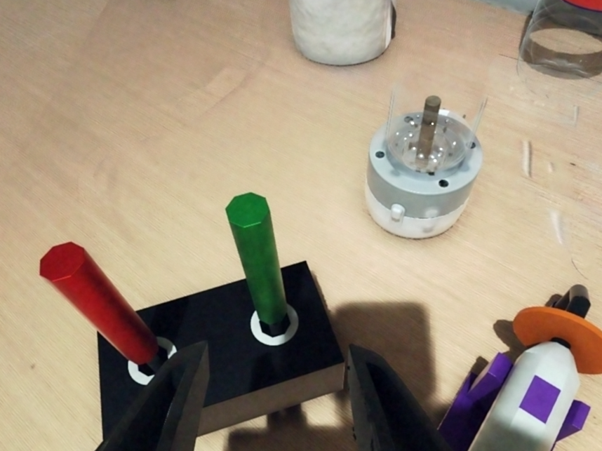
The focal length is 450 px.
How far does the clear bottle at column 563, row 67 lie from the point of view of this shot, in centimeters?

About 29.2 centimeters.

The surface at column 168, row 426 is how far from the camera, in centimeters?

About 7.5 centimeters.

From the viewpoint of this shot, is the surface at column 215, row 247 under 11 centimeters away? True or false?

False.

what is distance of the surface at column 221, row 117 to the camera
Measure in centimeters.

About 32.7 centimeters.

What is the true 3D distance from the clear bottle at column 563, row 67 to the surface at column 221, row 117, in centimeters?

About 22.5 centimeters.

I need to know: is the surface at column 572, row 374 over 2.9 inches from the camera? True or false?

True.

